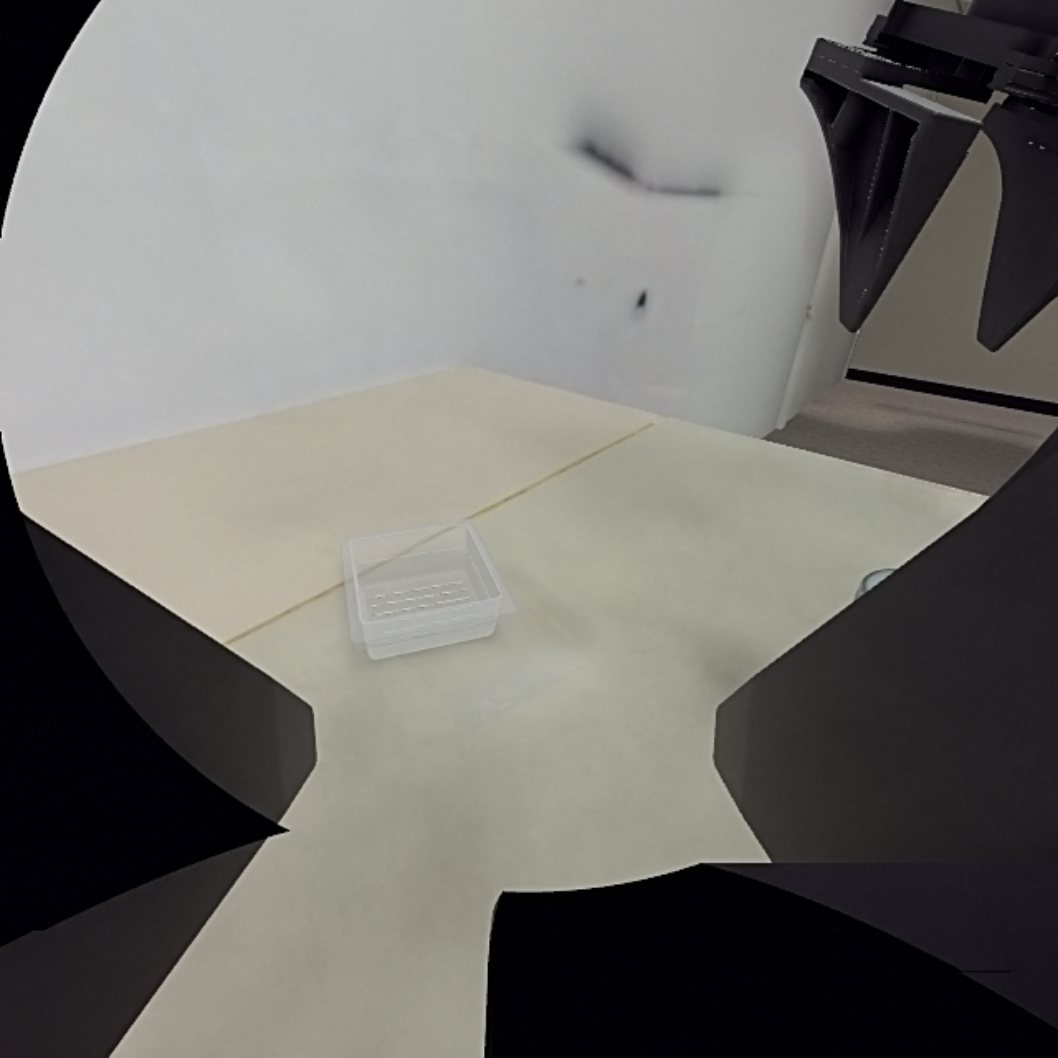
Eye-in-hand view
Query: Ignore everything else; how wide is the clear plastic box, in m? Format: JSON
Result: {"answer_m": 0.097}
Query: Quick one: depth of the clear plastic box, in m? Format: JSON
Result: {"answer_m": 0.405}
